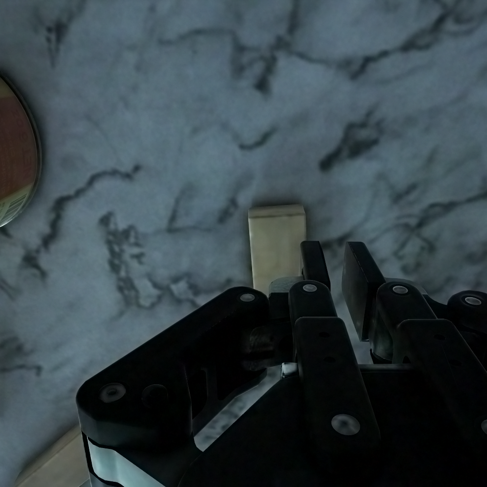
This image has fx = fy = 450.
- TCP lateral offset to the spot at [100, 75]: Left by 4 inches.
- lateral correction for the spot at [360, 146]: Right.
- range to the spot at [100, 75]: 7 inches.
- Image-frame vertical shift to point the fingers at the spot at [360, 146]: Up.
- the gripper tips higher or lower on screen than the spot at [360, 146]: Lower.
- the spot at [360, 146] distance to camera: 8 inches.
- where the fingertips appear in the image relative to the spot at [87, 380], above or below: Above.
